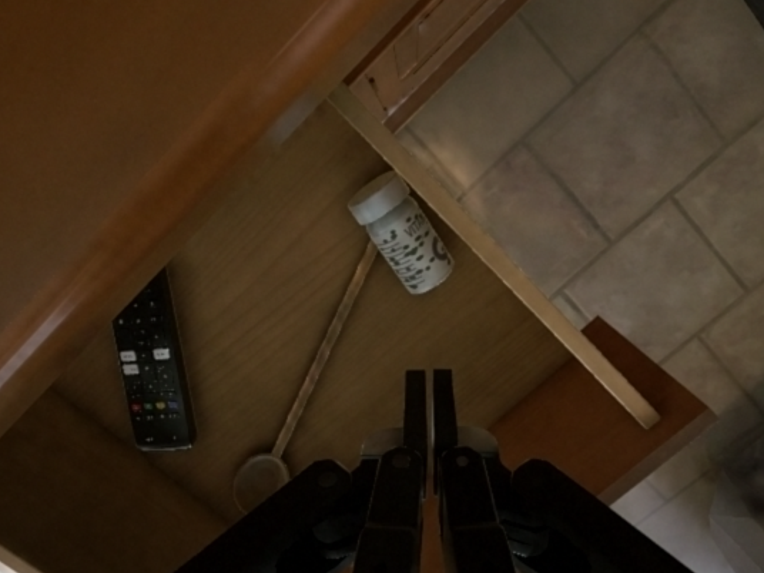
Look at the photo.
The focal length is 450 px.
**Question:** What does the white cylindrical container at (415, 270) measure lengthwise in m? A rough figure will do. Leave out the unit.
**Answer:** 0.06

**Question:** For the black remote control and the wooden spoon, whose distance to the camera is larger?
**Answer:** wooden spoon

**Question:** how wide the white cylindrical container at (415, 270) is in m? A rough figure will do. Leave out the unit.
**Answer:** 0.04

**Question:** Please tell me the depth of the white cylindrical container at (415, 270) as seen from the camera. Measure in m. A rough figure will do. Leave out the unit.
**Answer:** 0.30

